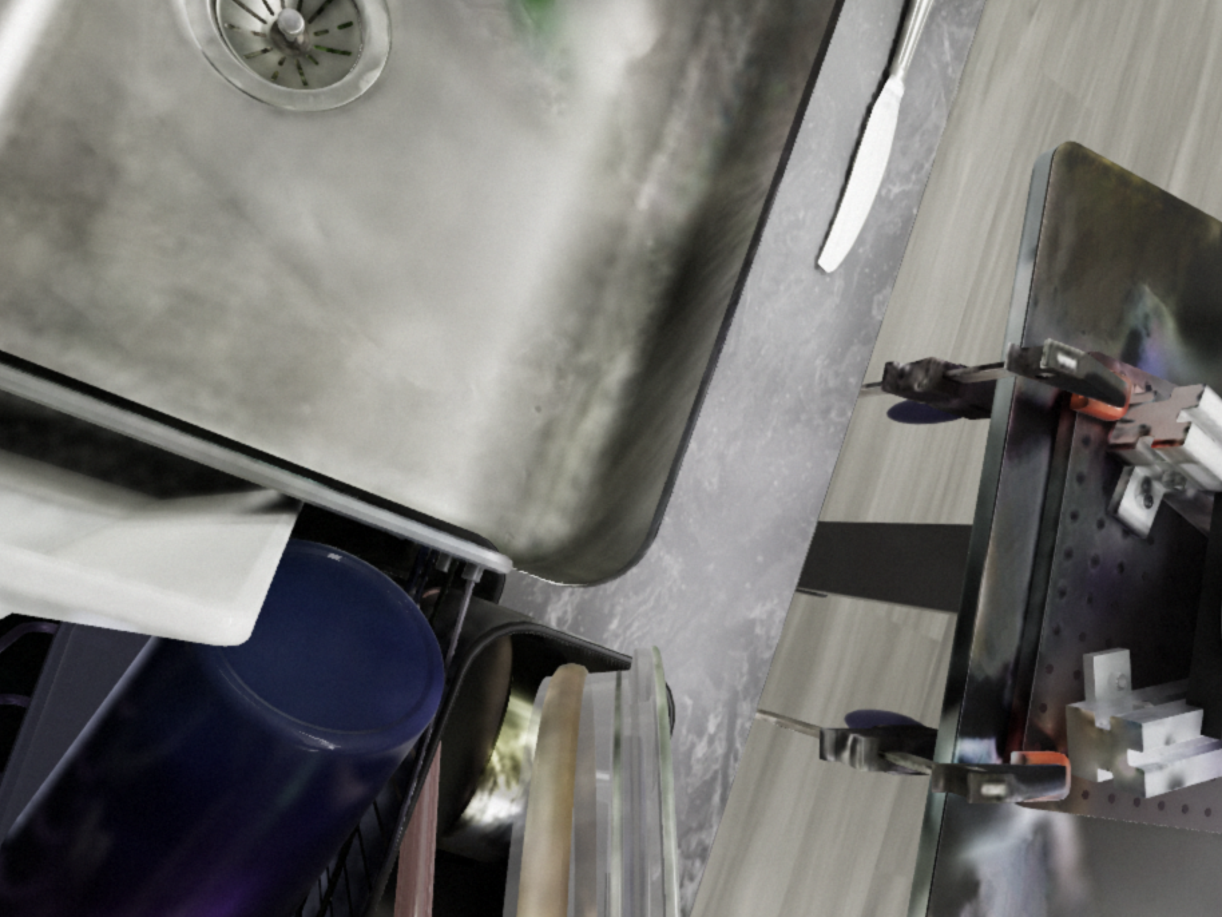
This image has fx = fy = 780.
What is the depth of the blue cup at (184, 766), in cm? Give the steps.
Physical size ≈ 6.2 cm
Edge pixels: (101, 705), (325, 870)
Size in pixels = sqrt((325 - 101)^2 + (870 - 705)^2) = 278 px
Depth = focal length * physical size / size in pixels = 780 * 6.2 / 278 = 17.4 cm
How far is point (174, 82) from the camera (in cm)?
44.1
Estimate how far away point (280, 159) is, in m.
0.46
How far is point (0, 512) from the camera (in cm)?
14.6
